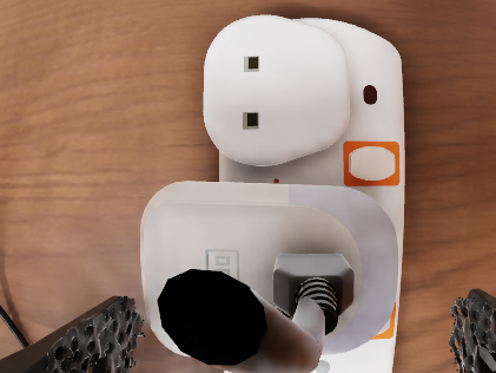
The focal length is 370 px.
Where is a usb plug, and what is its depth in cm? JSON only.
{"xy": [289, 269], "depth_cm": 6.8}
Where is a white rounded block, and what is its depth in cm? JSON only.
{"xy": [272, 80], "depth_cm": 11.5}
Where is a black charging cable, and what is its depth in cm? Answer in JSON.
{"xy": [212, 329], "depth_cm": 2.0}
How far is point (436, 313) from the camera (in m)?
0.144
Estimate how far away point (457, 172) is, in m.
0.142
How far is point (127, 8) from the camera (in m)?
0.144
